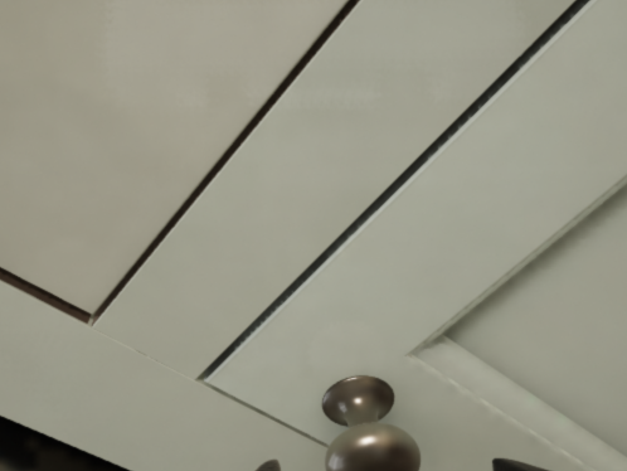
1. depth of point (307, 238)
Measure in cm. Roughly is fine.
Approximately 16 centimeters.
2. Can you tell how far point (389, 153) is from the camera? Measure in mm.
Approximately 144 millimeters.
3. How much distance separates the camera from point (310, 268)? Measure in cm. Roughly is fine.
Approximately 17 centimeters.
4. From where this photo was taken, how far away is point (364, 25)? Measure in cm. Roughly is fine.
Approximately 13 centimeters.
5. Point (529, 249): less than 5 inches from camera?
No.
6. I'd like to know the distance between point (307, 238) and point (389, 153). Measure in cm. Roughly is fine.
Approximately 3 centimeters.
